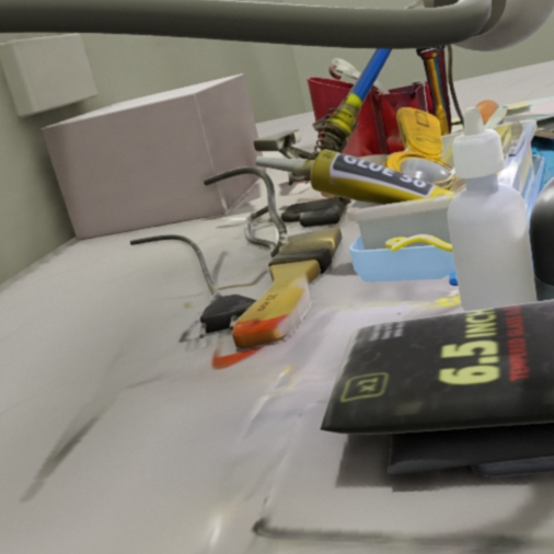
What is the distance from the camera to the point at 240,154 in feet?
2.802

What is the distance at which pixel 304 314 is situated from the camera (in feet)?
1.471

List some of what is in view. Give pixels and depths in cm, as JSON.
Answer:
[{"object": "blue soldering iron", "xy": [355, 94], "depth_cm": 68.6}, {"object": "yellow flat paint brush", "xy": [291, 275], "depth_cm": 48.7}]

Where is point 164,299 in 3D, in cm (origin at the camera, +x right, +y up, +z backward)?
(-8.3, -1.7, -54.3)

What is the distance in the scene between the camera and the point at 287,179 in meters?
0.884

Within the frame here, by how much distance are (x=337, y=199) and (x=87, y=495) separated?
0.425 meters

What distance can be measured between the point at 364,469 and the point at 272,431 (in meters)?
0.056

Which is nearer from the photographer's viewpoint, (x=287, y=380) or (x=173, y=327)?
(x=287, y=380)

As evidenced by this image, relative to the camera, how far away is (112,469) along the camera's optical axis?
32.4 cm

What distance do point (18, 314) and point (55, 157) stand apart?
25.2 centimetres

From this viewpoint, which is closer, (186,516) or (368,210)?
(186,516)

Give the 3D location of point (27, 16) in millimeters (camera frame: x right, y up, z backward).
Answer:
(-65, 68, -192)

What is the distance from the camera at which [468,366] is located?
0.882 ft

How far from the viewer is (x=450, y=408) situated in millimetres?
251

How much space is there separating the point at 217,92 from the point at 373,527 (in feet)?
2.081

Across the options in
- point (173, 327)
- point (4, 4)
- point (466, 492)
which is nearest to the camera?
point (4, 4)

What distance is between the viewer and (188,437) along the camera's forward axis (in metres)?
0.336

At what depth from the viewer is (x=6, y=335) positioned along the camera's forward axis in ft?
1.798
